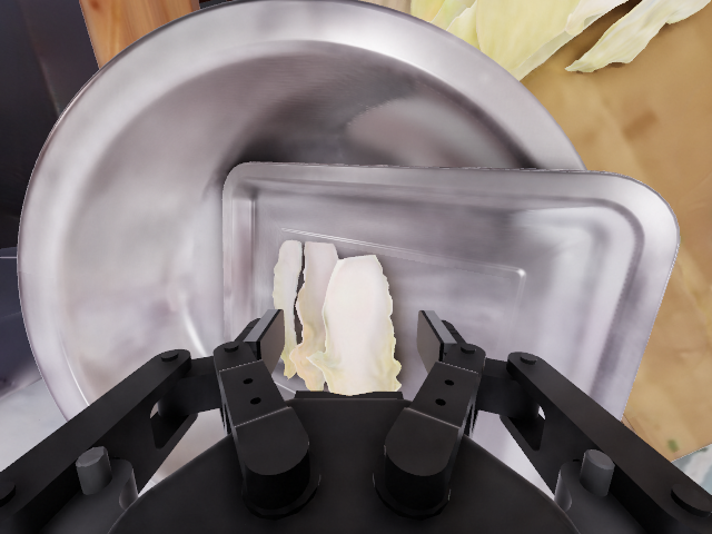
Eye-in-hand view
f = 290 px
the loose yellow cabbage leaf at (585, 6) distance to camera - 17.6 cm
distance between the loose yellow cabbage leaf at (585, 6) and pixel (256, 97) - 20.7 cm
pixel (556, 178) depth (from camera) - 13.1 cm
